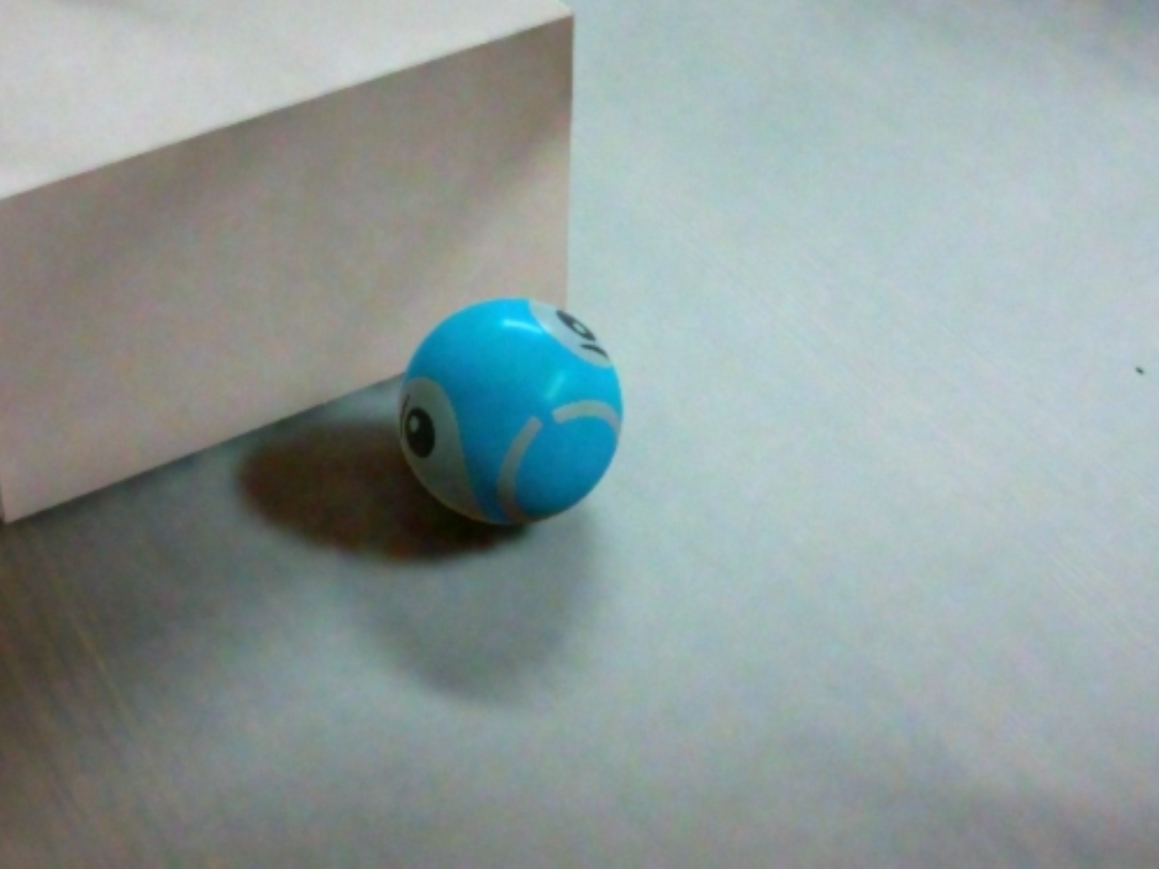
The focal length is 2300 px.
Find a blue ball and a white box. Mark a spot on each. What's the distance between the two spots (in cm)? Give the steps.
Blue ball: pixel (511, 403), depth: about 58.5 cm
White box: pixel (123, 256), depth: about 59.8 cm
Offset across the image: about 10.7 cm
Depth offset = 59.8 - 58.5 = 1.3 cm
Total distance = sqrt(offset across the image^2 + depth offset^2) = sqrt(10.7^2 + 1.3^2) = 10.8 cm
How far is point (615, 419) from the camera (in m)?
0.602
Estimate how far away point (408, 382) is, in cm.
60.4
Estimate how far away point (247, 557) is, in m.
0.615
